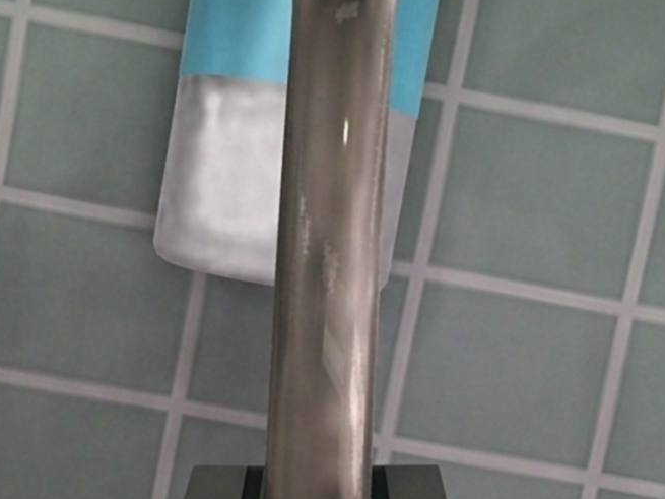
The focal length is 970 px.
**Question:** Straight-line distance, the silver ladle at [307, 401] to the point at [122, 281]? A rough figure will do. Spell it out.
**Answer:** Fourteen centimetres

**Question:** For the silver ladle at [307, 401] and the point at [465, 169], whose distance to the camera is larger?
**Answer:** The point at [465, 169]

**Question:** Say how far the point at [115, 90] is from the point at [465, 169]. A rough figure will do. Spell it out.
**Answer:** Eight centimetres

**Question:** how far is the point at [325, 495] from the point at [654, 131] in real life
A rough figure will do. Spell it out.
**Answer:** Sixteen centimetres

